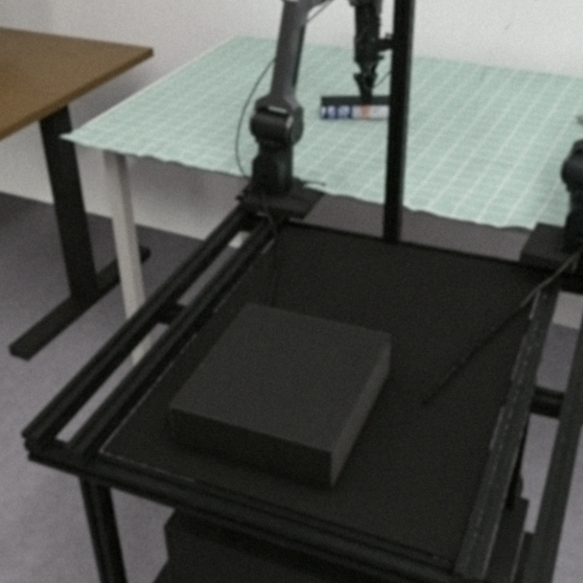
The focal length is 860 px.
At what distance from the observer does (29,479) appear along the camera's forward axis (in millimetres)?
2104

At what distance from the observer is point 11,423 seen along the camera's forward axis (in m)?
2.27

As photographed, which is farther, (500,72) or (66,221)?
(66,221)

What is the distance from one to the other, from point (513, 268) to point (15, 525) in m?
1.26

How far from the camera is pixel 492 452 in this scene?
3.733 ft

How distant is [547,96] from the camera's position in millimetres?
2120

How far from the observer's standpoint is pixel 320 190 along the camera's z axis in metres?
1.72

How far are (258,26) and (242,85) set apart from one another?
39.7 centimetres

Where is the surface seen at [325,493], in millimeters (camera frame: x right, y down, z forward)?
(42, 258, 1112)

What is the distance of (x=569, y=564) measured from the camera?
6.215 ft

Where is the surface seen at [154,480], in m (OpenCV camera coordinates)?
(-0.183, 0.252, 1.146)

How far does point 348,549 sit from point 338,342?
1.043 feet

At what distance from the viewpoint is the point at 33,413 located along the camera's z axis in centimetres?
230.6

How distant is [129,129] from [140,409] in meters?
0.95

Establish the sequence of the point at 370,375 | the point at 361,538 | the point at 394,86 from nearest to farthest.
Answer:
the point at 361,538 → the point at 370,375 → the point at 394,86

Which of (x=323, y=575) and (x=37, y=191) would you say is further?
(x=37, y=191)

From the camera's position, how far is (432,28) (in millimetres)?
2320
